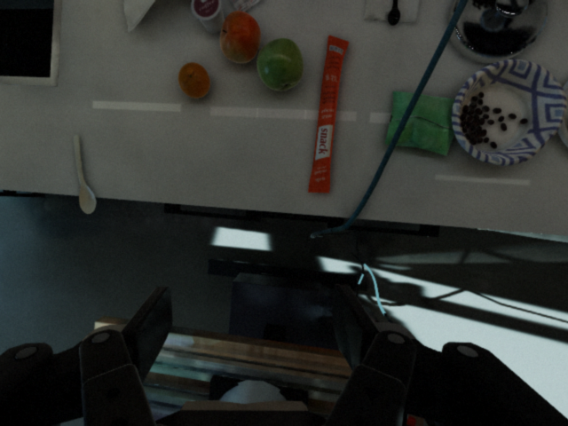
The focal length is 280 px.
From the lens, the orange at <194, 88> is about 438 millimetres away.
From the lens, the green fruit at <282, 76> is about 411 millimetres away.
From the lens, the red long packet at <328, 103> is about 454 millimetres away.
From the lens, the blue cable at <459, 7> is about 332 millimetres away.
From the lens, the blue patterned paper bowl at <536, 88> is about 434 millimetres away.
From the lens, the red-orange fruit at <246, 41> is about 418 millimetres away.
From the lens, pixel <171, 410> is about 493 millimetres away.
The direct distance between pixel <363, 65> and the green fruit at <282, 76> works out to 147 millimetres.
